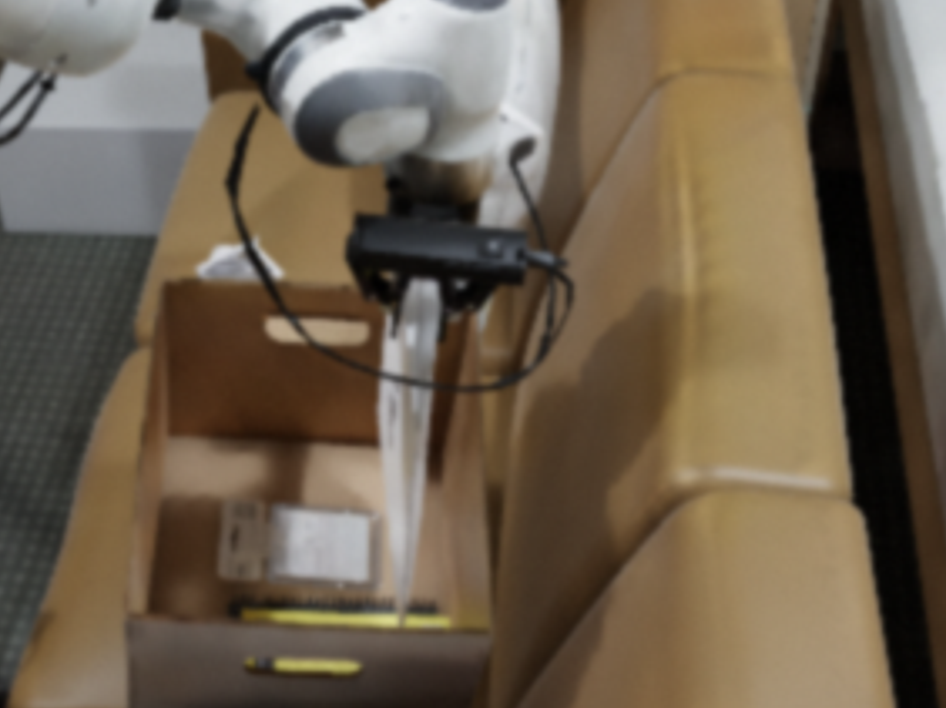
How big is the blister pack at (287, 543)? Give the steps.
Actual size ≈ 16.7 cm
Edges: (221, 539), (381, 550)
Size in pixels = √((381 - 221)² + (550 - 539)²) = 160 px
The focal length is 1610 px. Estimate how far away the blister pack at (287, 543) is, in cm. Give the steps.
Distance = focal length × actual size / size in pixels = 1610 × 16.7 / 160 = 168.0 cm
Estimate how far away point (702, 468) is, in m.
1.243
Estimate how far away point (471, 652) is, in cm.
137.8
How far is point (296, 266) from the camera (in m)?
2.054
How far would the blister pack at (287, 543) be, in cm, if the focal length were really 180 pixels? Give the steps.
Distance = focal length × actual size / size in pixels = 180 × 16.7 / 160 = 18.8 cm
